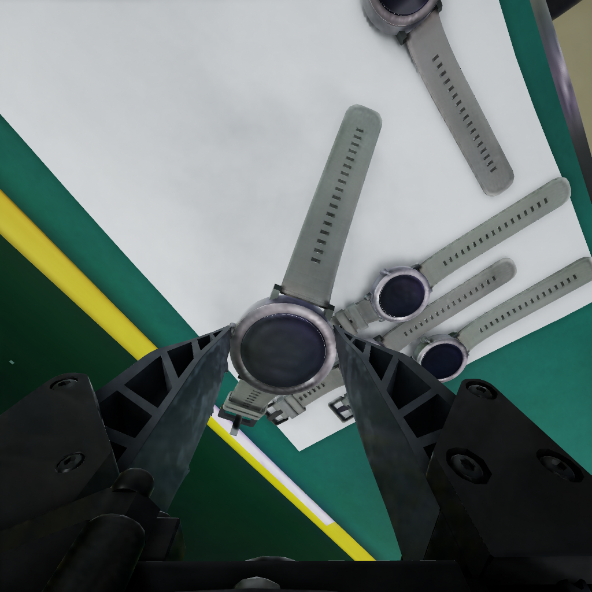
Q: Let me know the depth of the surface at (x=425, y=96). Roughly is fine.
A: Approx. 18 cm
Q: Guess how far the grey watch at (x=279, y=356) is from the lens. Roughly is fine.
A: Approx. 12 cm
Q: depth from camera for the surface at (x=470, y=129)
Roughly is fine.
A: Approx. 19 cm
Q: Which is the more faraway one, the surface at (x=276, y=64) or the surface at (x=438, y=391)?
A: The surface at (x=276, y=64)
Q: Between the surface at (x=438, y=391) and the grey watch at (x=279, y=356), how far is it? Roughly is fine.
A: Approx. 6 cm
